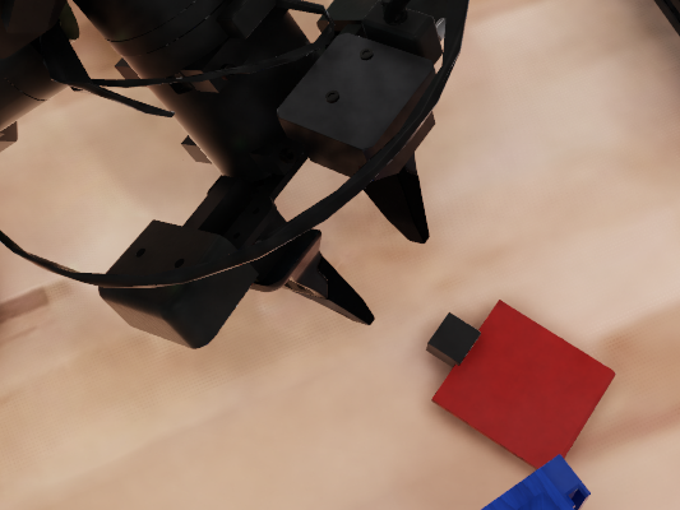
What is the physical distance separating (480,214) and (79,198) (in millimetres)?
192

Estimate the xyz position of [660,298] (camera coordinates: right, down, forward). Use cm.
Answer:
(14.6, 2.0, 53.2)

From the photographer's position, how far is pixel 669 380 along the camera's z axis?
1.688ft

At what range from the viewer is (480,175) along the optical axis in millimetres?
563

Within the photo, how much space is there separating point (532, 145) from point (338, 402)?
16.1 centimetres

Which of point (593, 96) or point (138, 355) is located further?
point (593, 96)

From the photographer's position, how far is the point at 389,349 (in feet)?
1.72

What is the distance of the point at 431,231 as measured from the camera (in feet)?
1.80

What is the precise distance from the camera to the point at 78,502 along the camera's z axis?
49.8cm

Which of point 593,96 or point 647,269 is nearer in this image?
point 647,269

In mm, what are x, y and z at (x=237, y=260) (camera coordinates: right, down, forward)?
(-32, 2, 371)

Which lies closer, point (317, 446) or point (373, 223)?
point (317, 446)

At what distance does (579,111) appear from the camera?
57.7cm

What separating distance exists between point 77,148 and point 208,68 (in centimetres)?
20.4

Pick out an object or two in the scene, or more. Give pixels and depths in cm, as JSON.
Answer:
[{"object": "red pane", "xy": [541, 386], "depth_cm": 51.0}]

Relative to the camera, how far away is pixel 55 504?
1.634 feet

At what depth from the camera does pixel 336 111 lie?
0.39m

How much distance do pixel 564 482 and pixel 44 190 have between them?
0.30 metres
